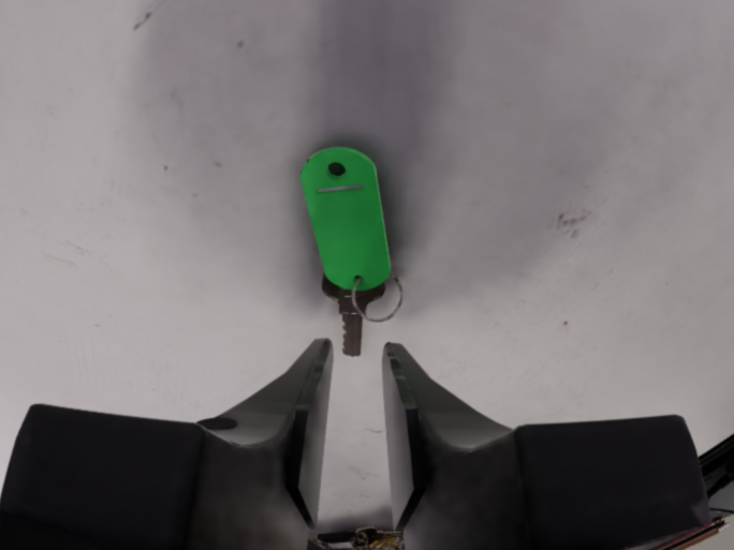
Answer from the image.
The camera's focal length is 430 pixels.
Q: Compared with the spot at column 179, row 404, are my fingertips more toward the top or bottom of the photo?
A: top
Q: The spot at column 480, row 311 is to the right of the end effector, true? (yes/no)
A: yes
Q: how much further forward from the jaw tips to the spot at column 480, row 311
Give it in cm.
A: 1.7 cm
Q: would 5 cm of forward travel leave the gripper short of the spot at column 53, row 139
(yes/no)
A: no
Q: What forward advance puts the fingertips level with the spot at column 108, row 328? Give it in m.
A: 0.012 m
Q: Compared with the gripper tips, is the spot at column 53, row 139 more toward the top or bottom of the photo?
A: top
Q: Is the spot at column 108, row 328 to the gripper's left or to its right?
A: left
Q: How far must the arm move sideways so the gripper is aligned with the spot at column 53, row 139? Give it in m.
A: 0.095 m to the left
